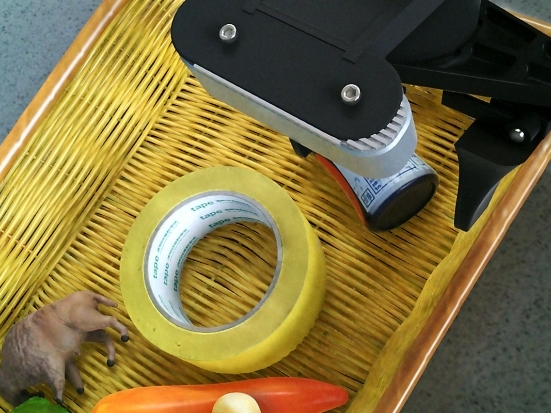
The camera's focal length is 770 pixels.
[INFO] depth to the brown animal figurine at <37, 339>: 0.449 m
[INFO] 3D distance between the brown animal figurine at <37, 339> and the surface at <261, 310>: 0.141 m
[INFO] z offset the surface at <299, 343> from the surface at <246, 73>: 0.214 m
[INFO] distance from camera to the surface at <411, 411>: 0.412 m
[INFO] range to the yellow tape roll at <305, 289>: 0.403 m
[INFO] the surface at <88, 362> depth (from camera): 0.469 m
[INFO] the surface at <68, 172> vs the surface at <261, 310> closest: the surface at <261, 310>
